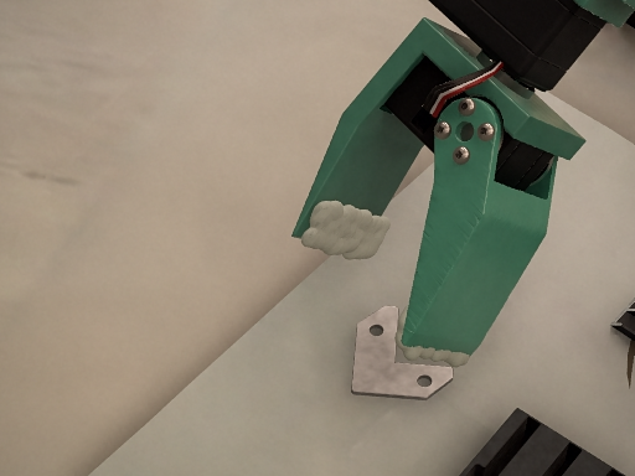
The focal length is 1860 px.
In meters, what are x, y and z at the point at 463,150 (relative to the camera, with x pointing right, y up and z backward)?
(0.041, 0.025, -0.530)

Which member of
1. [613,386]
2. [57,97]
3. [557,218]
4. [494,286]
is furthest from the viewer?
[57,97]

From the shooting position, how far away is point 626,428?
581 millimetres

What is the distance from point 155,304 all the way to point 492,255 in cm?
13.5

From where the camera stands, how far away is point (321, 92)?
0.69 metres

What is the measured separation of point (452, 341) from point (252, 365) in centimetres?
7.3

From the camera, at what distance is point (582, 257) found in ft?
2.04

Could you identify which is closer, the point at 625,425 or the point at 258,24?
the point at 625,425

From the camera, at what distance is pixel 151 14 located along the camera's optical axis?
71.1 centimetres

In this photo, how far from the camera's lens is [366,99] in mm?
554

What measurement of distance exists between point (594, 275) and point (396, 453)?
9.7cm

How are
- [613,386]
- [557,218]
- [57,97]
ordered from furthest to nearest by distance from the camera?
[57,97] > [557,218] > [613,386]

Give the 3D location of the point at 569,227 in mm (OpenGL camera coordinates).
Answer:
(85, 4, -631)

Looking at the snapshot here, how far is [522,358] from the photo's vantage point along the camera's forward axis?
1.957 feet

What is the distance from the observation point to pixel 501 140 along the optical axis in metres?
0.53

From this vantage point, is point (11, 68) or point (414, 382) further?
point (11, 68)

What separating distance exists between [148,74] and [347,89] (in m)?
0.07

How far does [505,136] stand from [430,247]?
3.8 cm

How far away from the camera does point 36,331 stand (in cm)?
61.8

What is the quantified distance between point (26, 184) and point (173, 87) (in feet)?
0.23

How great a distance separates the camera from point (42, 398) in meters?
0.60

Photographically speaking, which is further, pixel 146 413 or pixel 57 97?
pixel 57 97

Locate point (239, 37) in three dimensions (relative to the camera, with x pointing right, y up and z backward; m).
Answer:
(-0.029, 0.076, -0.704)
